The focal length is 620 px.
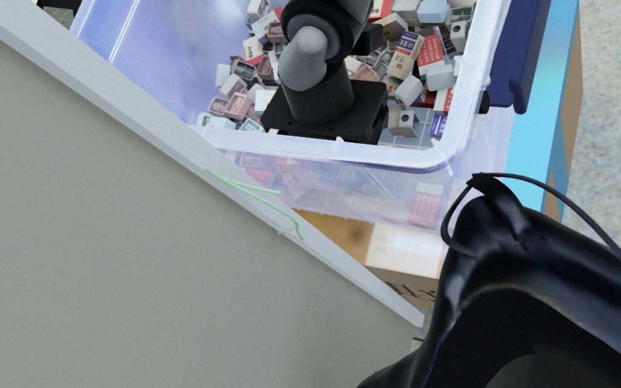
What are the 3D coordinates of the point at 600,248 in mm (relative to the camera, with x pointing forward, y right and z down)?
(334, 157, 29)

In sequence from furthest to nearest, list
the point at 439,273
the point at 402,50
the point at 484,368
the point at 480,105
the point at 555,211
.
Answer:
the point at 555,211
the point at 402,50
the point at 439,273
the point at 480,105
the point at 484,368

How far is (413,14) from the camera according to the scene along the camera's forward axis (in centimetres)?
66.3

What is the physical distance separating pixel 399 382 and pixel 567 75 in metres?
0.400

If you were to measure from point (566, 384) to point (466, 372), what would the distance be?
0.061 meters

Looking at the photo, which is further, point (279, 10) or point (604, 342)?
point (279, 10)

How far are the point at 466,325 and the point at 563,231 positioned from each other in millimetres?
73

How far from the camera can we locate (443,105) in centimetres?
63.5

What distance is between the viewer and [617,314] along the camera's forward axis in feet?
0.992

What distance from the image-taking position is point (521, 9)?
445 millimetres

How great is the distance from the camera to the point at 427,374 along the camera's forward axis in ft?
1.187

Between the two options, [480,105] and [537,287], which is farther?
[480,105]

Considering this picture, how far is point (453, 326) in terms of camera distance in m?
0.341

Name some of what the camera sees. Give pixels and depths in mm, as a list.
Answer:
- cardboard box (565,151): 719 mm
- grey sharpener (406,122): 639 mm
- red eraser (435,53): 648 mm
- pink sharpener (233,83): 729 mm

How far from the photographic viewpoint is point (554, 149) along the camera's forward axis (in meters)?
0.625

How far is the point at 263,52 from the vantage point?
76.2 cm

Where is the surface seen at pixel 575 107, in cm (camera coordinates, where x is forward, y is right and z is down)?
(76.3, 32.7, -10.6)

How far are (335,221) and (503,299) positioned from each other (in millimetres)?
353
